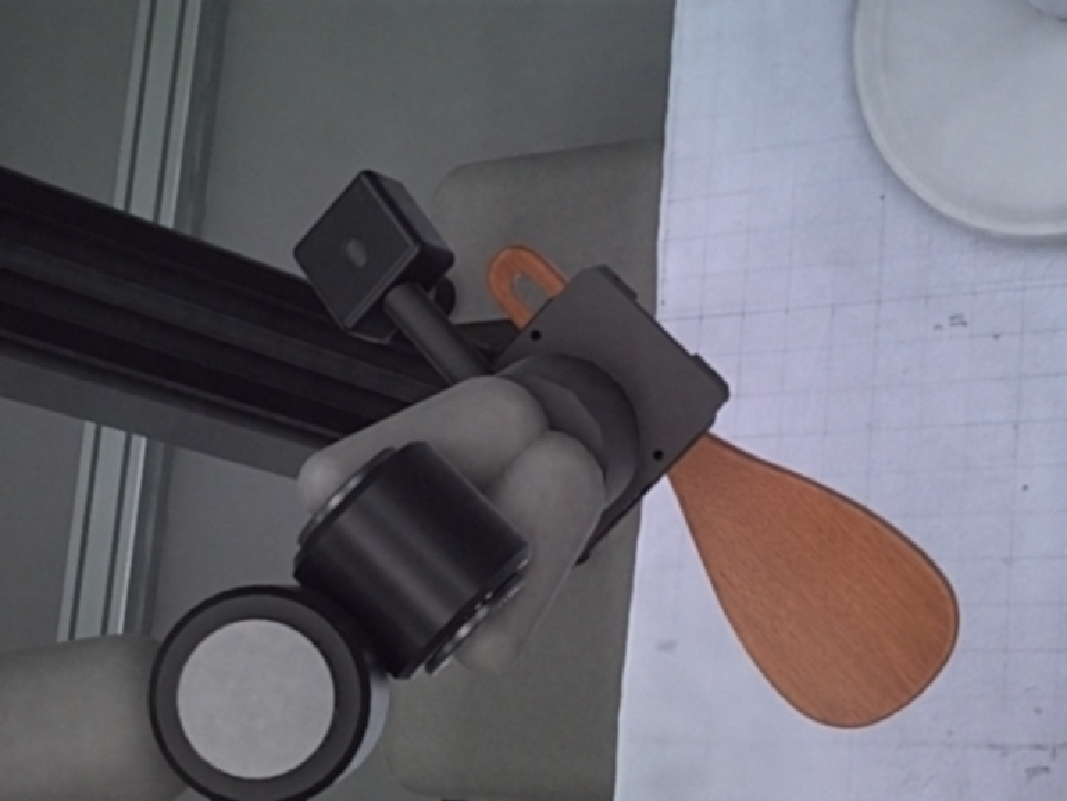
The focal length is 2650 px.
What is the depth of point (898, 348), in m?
1.164
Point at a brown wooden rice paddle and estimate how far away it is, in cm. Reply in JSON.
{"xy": [817, 636], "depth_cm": 97.3}
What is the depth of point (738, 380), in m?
1.210
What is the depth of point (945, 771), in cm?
110.6
